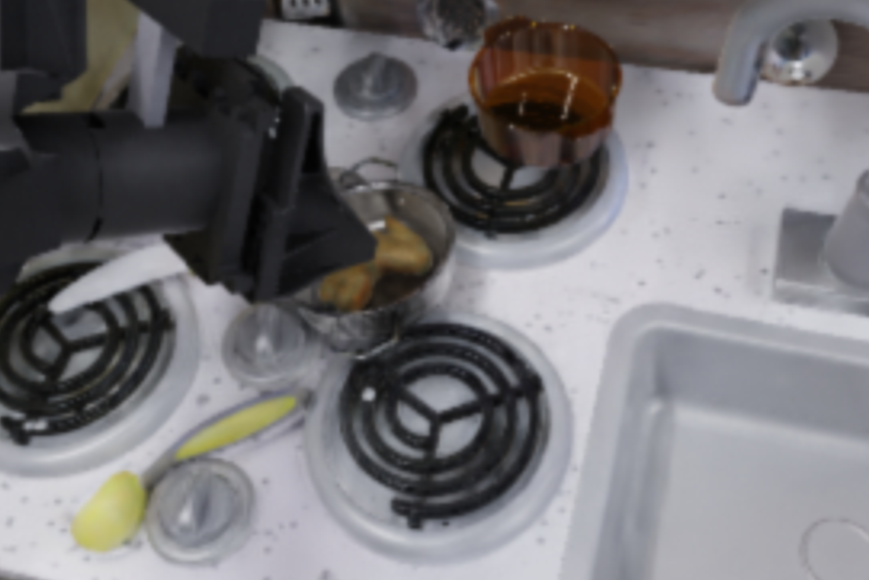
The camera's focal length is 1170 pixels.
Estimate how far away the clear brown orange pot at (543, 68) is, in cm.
69.1
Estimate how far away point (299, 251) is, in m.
0.563
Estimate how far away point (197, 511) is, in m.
0.549
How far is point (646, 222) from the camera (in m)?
0.664
